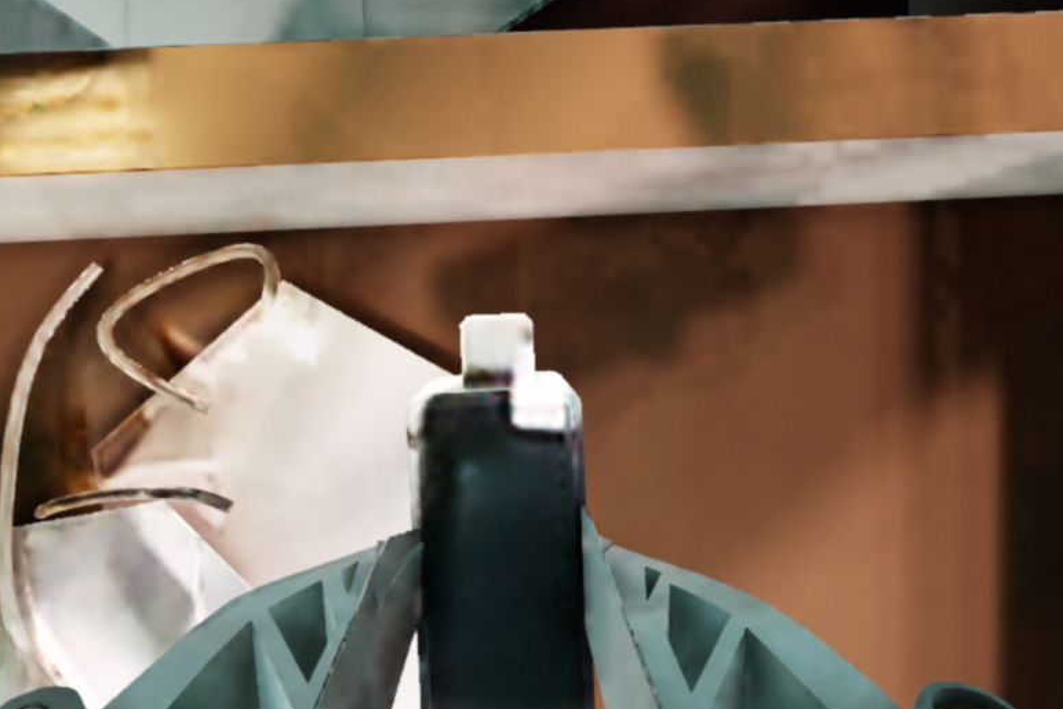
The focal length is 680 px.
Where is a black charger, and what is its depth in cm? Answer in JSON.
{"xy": [503, 610], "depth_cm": 10.7}
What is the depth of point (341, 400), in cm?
19.4
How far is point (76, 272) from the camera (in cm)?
20.1
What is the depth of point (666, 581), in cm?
9.2
